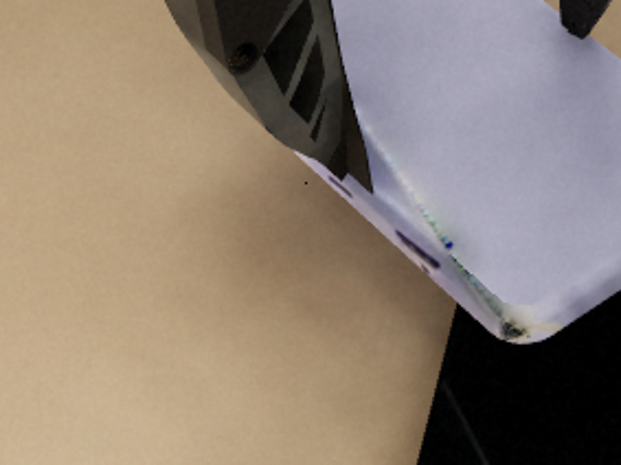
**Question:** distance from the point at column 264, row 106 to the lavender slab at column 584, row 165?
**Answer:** 7.2 cm

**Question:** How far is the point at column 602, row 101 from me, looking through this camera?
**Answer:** 45.2 cm

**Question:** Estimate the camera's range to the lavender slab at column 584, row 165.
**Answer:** 44.0 cm

